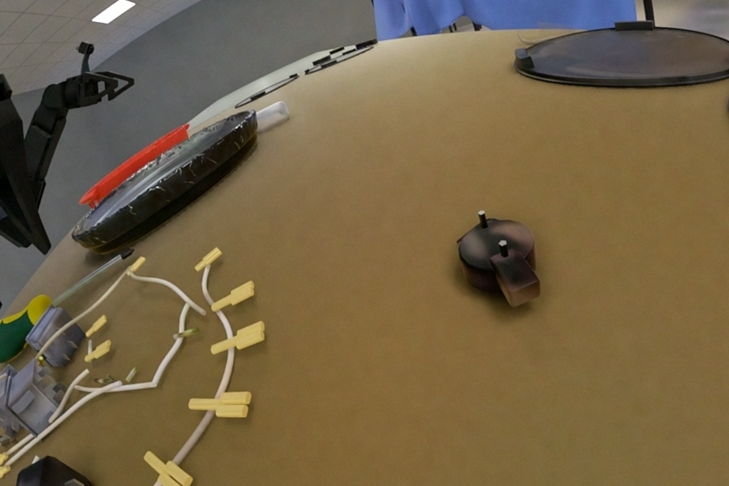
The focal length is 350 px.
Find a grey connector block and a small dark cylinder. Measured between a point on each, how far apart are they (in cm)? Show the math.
Grey connector block: at (47, 396), depth ≈ 8.2 cm
Small dark cylinder: at (492, 258), depth ≈ 8.4 cm
Offset across the image ≈ 19.2 cm
Depth offset = 8.4 − 8.2 = 0.2 cm
Total distance = √(offset across the image² + depth offset²) = √(19.2² + 0.2²) = 19.2 cm
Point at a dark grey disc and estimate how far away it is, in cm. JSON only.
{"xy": [582, 61], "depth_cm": 22.4}
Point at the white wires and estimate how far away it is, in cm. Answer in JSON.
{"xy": [216, 403], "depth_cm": 7.4}
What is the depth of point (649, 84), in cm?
15.8
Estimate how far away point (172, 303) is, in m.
0.14
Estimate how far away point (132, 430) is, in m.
0.08
